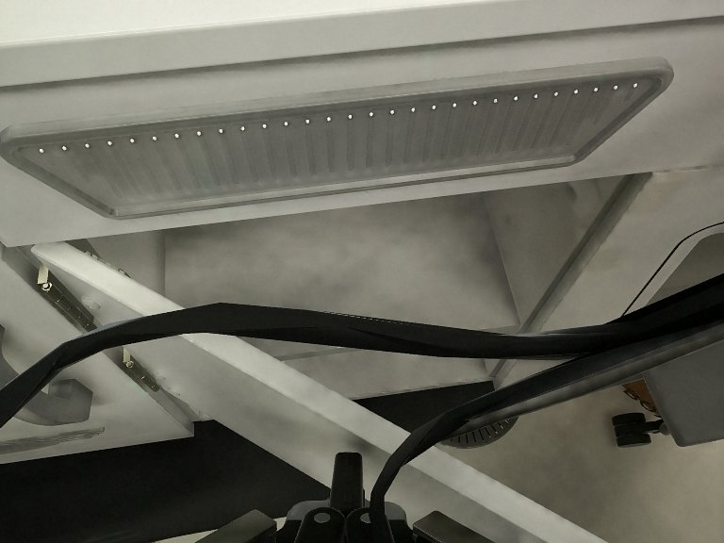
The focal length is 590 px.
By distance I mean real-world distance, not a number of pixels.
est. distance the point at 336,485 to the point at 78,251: 12.4 centimetres.
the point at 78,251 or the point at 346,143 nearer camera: The point at 346,143.
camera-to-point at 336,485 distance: 18.0 centimetres.
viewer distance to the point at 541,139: 19.3 centimetres.
